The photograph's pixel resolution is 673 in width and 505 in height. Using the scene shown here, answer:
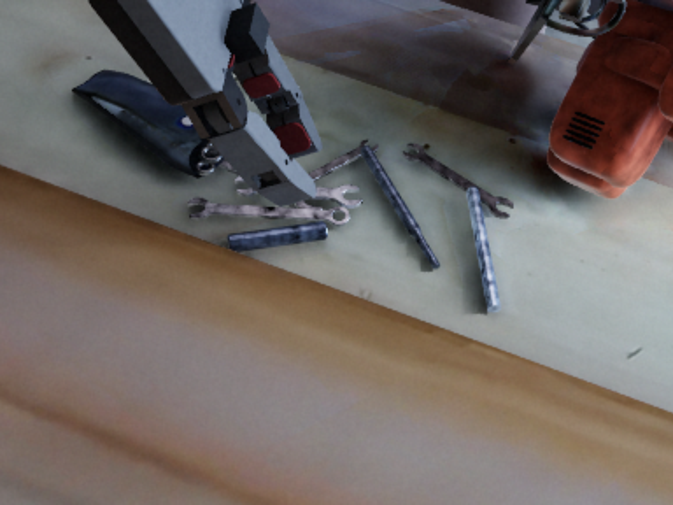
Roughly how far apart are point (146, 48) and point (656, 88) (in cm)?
43.9

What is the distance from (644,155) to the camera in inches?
30.43

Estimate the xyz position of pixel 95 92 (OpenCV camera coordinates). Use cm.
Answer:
(-24.2, -16.1, 86.7)

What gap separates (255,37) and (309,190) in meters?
0.152

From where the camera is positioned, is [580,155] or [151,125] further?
[151,125]

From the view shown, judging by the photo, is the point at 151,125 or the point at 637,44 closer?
the point at 637,44

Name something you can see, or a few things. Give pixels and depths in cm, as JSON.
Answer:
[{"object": "ring spanner", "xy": [242, 213], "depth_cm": 79.6}, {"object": "larger silver open-end wrench", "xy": [351, 204], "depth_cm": 80.3}, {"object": "steel rod", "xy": [405, 213], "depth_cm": 80.3}, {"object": "orange circular saw", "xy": [659, 83], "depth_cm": 72.4}]

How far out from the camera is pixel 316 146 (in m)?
0.794

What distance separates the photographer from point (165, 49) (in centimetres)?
60.2

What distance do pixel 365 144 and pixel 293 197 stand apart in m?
0.148

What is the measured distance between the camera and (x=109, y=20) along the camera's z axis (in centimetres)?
58.6

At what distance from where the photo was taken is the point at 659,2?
732 millimetres

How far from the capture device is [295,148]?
31.23 inches

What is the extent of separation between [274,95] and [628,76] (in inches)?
12.55

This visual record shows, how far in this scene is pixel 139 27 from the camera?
589mm

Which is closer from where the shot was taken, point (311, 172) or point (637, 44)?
point (637, 44)

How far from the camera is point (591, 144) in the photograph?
76.3 centimetres

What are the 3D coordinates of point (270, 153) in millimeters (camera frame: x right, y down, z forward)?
(-53, -81, 695)
